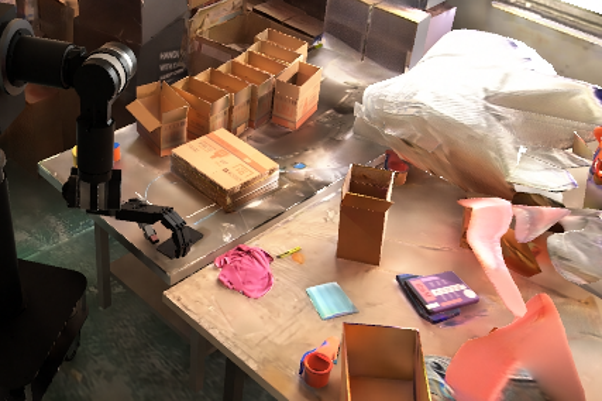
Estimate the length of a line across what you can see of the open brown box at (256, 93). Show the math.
Real span ≈ 25.6 cm
Endpoints: (239, 62), (269, 116)
Apparent span = √((269 − 239)² + (116 − 62)²) = 62 px
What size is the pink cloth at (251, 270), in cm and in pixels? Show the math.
Real span ≈ 20.4 cm
Endpoints: (218, 257), (273, 280)
Apparent span = √((273 − 218)² + (280 − 257)²) = 60 px
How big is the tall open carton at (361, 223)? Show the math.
Real span ≈ 32.6 cm
Endpoints: (354, 260), (373, 166)
Apparent span = √((373 − 354)² + (260 − 166)²) = 96 px
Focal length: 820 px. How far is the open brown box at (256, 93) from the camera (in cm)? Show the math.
Distance = focal length × real span ÷ apparent span = 820 × 25.6 ÷ 62 = 338.6 cm
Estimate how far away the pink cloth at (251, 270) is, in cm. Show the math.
Distance = focal length × real span ÷ apparent span = 820 × 20.4 ÷ 60 = 278.8 cm
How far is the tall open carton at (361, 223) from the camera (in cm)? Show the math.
Distance = focal length × real span ÷ apparent span = 820 × 32.6 ÷ 96 = 278.5 cm
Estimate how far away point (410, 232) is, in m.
2.959
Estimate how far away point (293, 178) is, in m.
3.113
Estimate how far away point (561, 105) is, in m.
3.099
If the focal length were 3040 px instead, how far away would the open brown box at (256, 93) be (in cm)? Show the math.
Distance = focal length × real span ÷ apparent span = 3040 × 25.6 ÷ 62 = 1255.2 cm
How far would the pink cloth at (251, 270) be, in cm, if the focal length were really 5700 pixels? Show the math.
Distance = focal length × real span ÷ apparent span = 5700 × 20.4 ÷ 60 = 1938.0 cm
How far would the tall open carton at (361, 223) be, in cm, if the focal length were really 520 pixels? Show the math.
Distance = focal length × real span ÷ apparent span = 520 × 32.6 ÷ 96 = 176.6 cm
